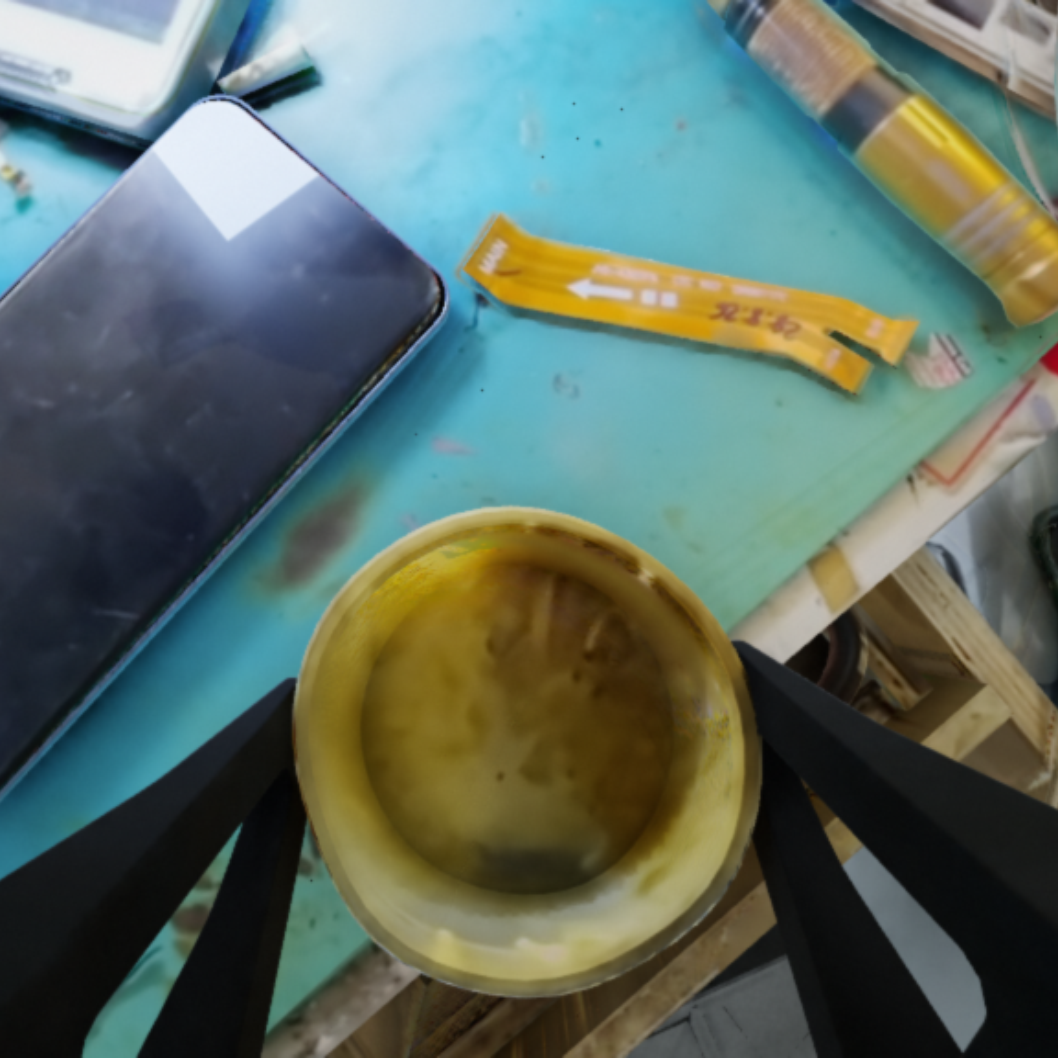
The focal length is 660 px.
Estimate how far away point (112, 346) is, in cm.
14.7
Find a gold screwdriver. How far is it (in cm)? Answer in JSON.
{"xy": [1046, 270], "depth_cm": 14.0}
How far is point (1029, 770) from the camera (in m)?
0.239
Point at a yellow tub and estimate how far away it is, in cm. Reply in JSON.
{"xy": [483, 724], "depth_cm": 12.7}
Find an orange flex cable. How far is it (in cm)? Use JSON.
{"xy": [742, 309], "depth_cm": 15.6}
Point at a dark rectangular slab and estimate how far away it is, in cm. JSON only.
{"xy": [322, 449], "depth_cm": 14.7}
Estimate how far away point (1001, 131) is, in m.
0.162
